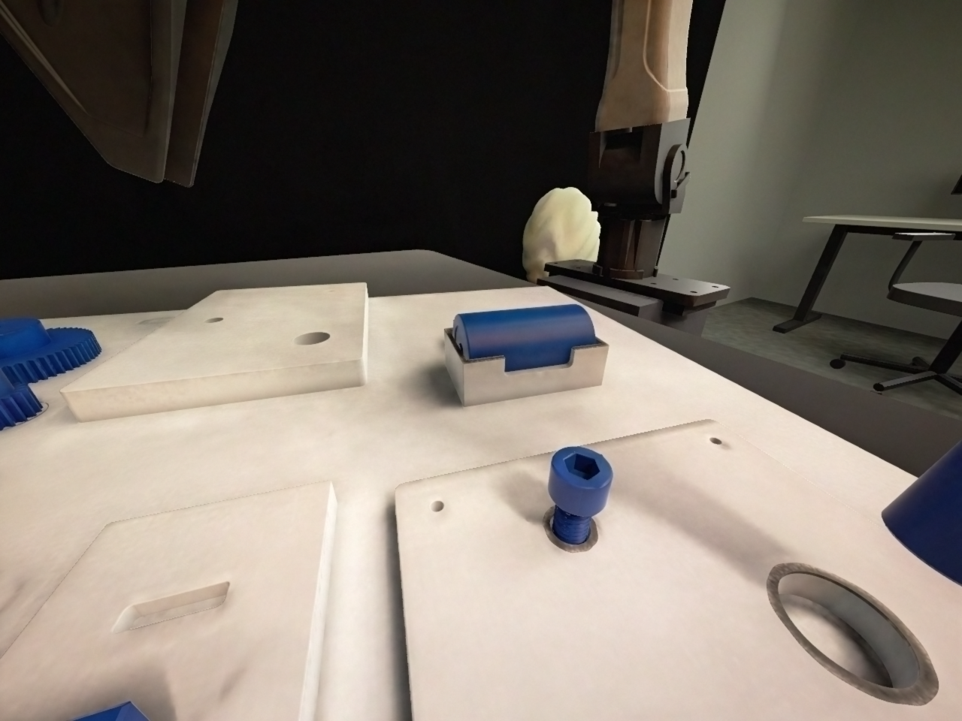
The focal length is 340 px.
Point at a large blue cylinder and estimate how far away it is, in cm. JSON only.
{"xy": [530, 326], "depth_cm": 14.1}
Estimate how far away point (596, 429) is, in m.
0.126
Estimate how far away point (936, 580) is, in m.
0.068
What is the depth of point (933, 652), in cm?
5.8
